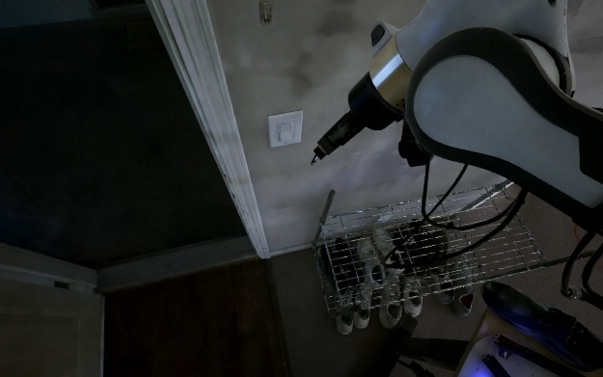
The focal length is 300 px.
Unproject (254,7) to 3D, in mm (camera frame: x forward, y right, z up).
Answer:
(419, -67, 257)

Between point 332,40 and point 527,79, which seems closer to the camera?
point 527,79

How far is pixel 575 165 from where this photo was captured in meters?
0.19

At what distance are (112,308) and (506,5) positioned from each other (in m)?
2.04

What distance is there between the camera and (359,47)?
532 mm

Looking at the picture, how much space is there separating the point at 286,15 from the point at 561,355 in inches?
41.49

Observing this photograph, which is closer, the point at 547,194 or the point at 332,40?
the point at 547,194

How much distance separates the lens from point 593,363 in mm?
733

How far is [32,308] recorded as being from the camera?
1161mm

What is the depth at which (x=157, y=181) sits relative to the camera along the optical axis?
6.687 feet

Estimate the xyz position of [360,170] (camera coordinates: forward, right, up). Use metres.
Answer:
(1.015, 0.202, 0.063)

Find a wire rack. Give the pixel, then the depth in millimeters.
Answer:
(327, 204), 1118 millimeters

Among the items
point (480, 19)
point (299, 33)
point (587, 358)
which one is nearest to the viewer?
point (480, 19)

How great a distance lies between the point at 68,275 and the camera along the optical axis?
1.47 meters

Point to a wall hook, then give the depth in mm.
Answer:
(264, 16), 429 mm

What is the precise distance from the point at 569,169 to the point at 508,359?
85.8cm

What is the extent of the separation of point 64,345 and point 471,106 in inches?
68.01

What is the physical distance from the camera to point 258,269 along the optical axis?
1.78 meters

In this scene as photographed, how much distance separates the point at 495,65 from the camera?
19.7 centimetres

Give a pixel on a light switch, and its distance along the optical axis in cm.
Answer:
(297,125), 68.6 cm
